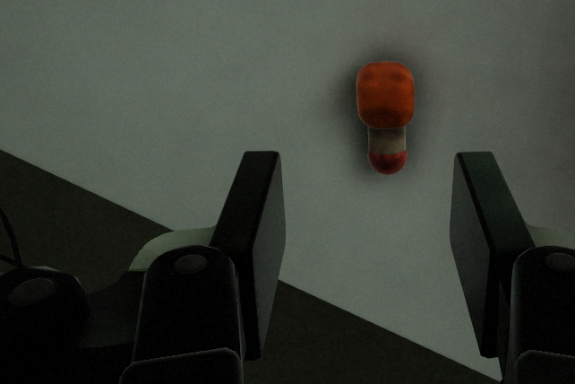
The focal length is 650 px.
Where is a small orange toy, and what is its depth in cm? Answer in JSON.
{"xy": [377, 79], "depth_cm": 18.1}
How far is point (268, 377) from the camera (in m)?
1.30
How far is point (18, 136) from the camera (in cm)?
21.8
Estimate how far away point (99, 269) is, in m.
1.21
